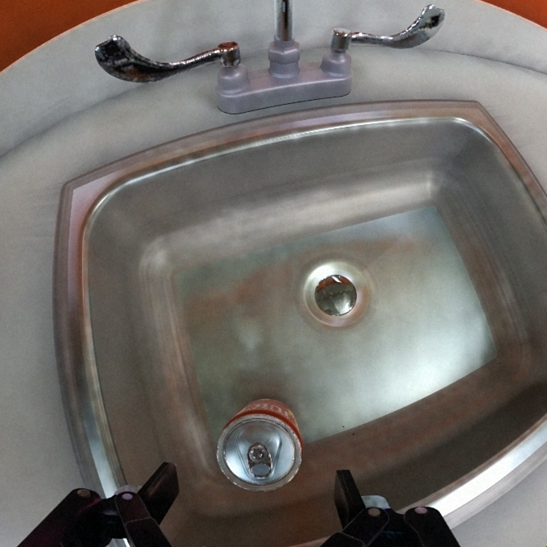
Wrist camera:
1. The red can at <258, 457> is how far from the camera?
157 mm or so.
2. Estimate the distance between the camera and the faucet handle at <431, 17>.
Somewhere near 165 mm.
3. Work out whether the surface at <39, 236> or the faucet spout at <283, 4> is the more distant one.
The surface at <39, 236> is the more distant one.
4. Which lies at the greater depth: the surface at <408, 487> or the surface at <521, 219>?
The surface at <521, 219>, it's more distant.
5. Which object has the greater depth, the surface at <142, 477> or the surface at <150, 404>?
The surface at <150, 404> lies farther out.
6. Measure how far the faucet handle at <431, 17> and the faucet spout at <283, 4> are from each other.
Just about 138 mm.
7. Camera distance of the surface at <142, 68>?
It's about 169 mm away.
